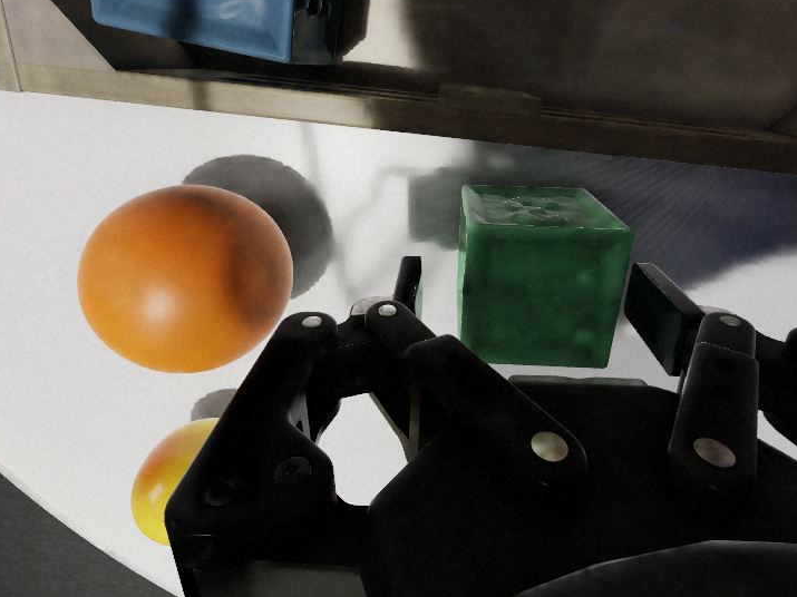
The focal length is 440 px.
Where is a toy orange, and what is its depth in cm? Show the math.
Position in the image: (201, 305)
Opposite edges: (185, 184), (185, 373)
Apparent size = 373 - 184 = 189 px
True size: about 6.6 cm
Depth = focal length * true size / apparent size = 440 * 6.6 / 189 = 15.4 cm
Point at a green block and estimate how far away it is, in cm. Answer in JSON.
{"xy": [555, 307], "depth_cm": 15.4}
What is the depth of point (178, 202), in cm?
14.9
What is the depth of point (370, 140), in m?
0.186
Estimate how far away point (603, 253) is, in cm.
14.8
